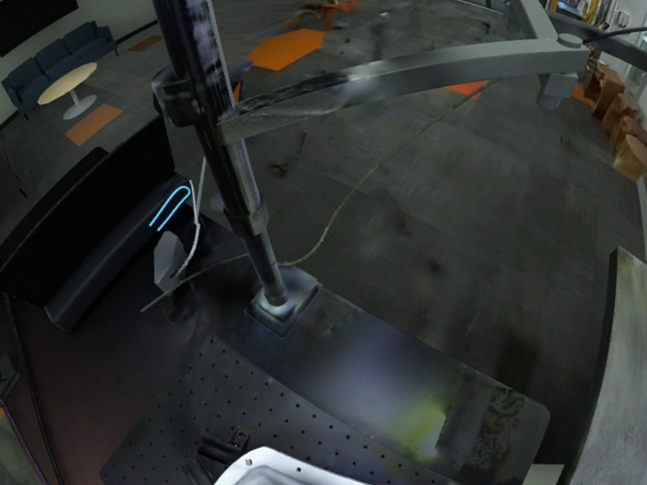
The real-world distance between point [268, 308] and the black computer equipment at [111, 229] is approximately 12.4 inches.
Straight-line distance, point [479, 54] to point [136, 291]: 22.3 inches.
For point [512, 479] versus the black computer equipment at [111, 229], closer to the camera is point [512, 479].
